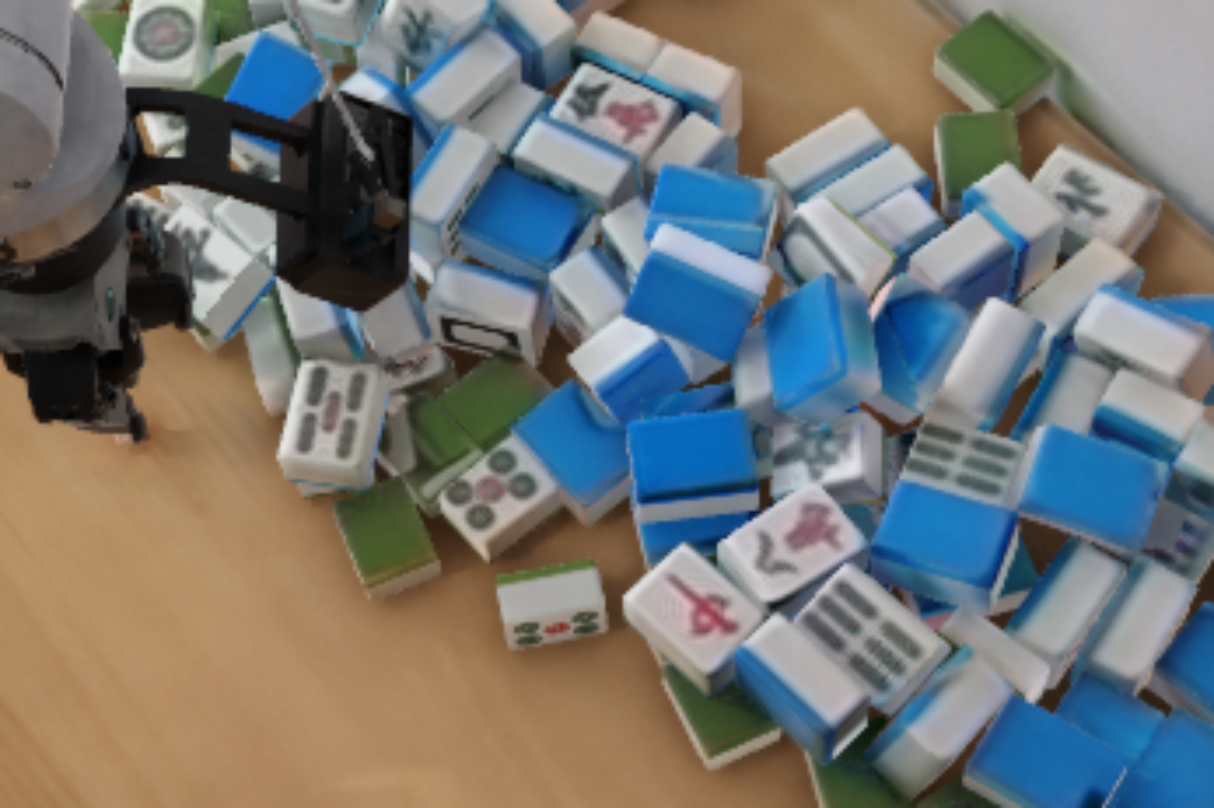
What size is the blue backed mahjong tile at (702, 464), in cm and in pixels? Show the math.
Physical span ≈ 4.3 cm
Edge pixels: (633, 473), (755, 458)
Span in the image = √((755 - 633)² + (473 - 458)²) = 123 px
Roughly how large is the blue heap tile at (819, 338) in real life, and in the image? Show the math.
Physical span ≈ 4.9 cm
Edge pixels: (811, 280), (831, 419)
Span in the image = √((831 - 811)² + (419 - 280)²) = 140 px
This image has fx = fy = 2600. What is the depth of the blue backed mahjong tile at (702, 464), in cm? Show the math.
Distance = focal length × physical span / span in the image = 2600 × 4.3 / 123 = 90.9 cm
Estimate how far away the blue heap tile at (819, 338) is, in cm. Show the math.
Distance = focal length × physical span / span in the image = 2600 × 4.9 / 140 = 91.0 cm
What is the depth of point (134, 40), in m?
1.04
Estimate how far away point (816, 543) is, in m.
0.89
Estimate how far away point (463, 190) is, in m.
0.97
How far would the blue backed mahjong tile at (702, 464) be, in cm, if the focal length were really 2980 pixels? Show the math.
Distance = focal length × physical span / span in the image = 2980 × 4.3 / 123 = 104.2 cm
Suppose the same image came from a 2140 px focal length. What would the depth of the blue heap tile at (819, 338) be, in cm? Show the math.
Distance = focal length × physical span / span in the image = 2140 × 4.9 / 140 = 74.9 cm
